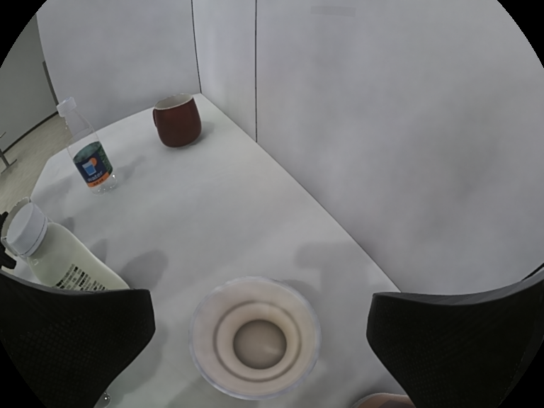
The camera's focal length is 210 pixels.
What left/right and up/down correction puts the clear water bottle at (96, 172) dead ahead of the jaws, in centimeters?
left by 27.9 centimeters, up by 11.9 centimeters
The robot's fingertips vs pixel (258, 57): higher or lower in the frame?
lower
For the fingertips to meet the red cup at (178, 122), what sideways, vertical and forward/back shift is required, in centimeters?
left by 16.3 centimeters, up by 22.4 centimeters, forward by 23.3 centimeters
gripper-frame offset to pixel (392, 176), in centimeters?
right by 11.2 centimeters, up by 8.2 centimeters, forward by 8.2 centimeters
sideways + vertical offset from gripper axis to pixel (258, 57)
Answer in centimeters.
left by 1.5 centimeters, up by 28.8 centimeters
